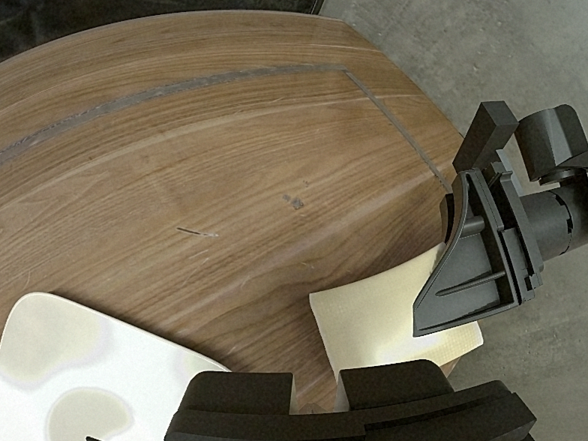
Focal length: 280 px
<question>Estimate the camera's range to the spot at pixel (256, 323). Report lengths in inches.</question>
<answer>8.6</answer>
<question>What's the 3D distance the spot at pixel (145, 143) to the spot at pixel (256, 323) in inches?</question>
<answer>8.4</answer>
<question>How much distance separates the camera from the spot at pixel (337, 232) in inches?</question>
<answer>11.4</answer>
